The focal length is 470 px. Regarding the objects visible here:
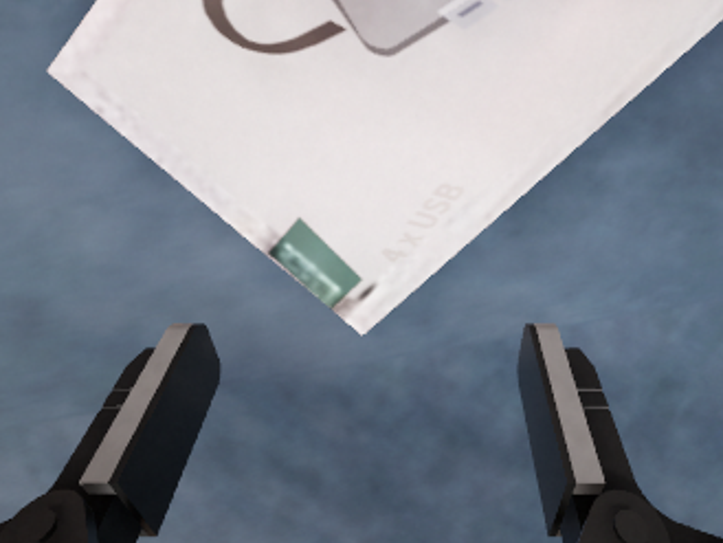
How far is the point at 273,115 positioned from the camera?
0.116 m

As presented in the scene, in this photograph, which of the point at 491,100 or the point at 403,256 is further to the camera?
the point at 403,256

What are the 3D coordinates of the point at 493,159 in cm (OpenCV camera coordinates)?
(3.4, -3.0, 11.5)

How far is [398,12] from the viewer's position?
101mm

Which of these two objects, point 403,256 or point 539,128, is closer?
point 539,128

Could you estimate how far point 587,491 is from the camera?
86mm

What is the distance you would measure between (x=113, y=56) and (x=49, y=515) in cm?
9.4

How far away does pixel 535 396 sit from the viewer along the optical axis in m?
0.106

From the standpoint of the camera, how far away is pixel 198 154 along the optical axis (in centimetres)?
12.4

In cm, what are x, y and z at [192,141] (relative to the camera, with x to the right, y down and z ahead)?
(-4.2, -3.5, 12.2)

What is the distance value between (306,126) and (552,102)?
62 mm

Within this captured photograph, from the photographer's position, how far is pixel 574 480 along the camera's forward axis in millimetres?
85

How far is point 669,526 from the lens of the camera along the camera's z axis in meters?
0.081

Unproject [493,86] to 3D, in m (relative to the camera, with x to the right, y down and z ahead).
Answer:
(0.033, -0.046, 0.106)

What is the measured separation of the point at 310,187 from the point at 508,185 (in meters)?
0.052

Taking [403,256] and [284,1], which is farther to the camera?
[403,256]

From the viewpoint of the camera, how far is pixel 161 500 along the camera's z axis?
11.0cm

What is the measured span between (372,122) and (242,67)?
0.034 m

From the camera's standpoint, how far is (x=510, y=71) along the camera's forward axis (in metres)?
0.104

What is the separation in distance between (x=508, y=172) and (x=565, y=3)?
43 millimetres
